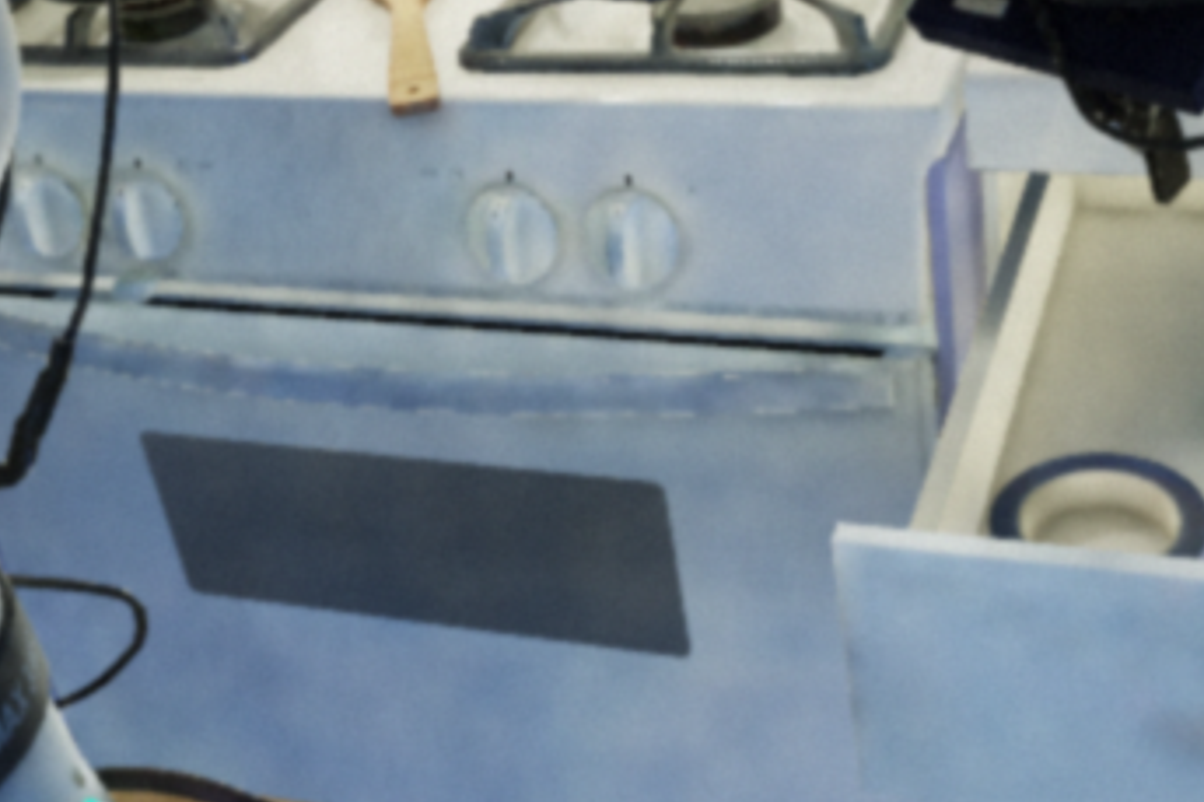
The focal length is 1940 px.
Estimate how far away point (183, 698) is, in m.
1.493
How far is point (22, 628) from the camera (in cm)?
59.7
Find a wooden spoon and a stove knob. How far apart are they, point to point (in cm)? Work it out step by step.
Wooden spoon: at (421, 92), depth ≈ 111.3 cm
Stove knob: at (33, 215), depth ≈ 122.4 cm
Gap across the image ≈ 26.4 cm
Depth gap = 122.4 − 111.3 = 11.1 cm
Straight-line distance = √(gap across the image² + depth gap²) = √(26.4² + 11.1²) = 28.6 cm
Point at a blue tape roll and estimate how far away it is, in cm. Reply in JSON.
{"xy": [1128, 495], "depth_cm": 98.4}
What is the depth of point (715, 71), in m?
1.097
